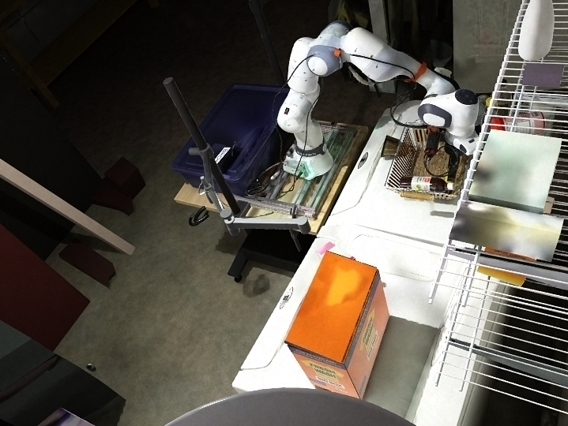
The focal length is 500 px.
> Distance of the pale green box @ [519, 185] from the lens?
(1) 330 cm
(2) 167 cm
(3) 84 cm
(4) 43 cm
3
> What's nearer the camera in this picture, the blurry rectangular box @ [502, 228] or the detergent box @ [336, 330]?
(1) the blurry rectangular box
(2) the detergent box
1
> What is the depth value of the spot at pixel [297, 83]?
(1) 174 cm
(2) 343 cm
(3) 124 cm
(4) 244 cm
1
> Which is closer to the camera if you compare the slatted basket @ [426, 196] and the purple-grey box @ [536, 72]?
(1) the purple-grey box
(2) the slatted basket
1
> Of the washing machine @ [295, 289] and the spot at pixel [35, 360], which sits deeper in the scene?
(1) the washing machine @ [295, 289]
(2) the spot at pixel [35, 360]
2
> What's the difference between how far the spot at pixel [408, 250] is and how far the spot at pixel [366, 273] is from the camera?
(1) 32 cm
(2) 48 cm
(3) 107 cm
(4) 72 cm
1
